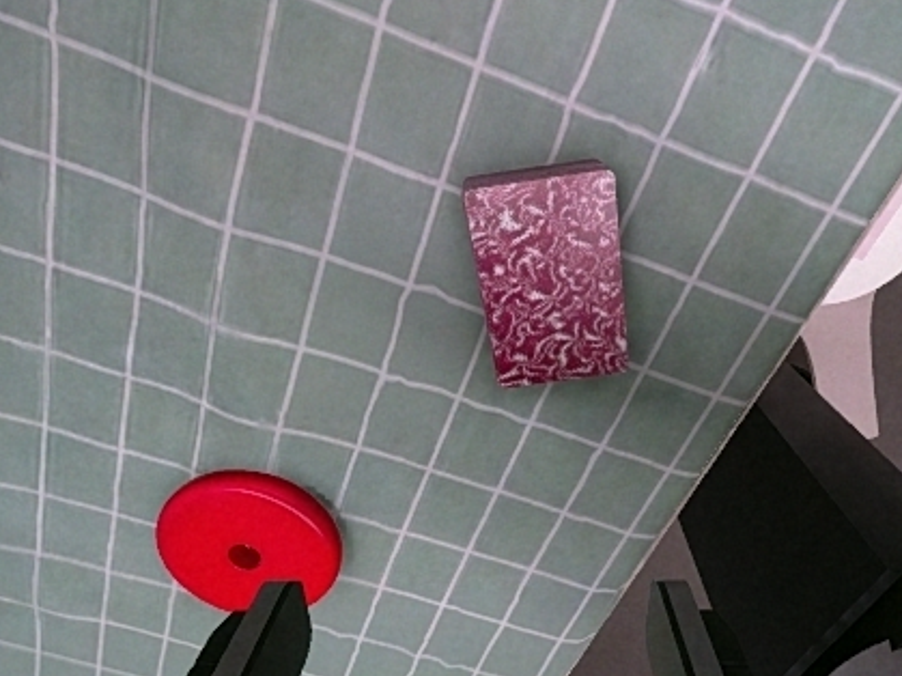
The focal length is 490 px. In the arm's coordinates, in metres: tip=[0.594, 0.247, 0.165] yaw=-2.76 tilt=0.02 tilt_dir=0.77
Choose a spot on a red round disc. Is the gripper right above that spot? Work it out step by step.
Red round disc: at (214, 502)
Spot straight below the gripper: (501, 368)
Error right in the image ≈ -0.147 m
Error up in the image ≈ -0.080 m
Image right, in the arm's axes = (cos(yaw), sin(yaw)) = (cos(-2.76), sin(-2.76)) = (-0.928, -0.372)
Image up, in the arm's axes = (-sin(yaw), cos(yaw)) = (0.372, -0.928)
Move = error right · image right + error up · image up = -0.147 · (-0.928, -0.372) + (-0.080) · (0.372, -0.928) = (0.107, 0.129) m
New position = tip + move = (0.594, 0.247) + (0.107, 0.129) = (0.701, 0.376) m
Length of the move = √(0.107² + 0.129²) = 0.168 m
Lined up (within 0.02 m)? 0.168 ≥ 0.02, so no
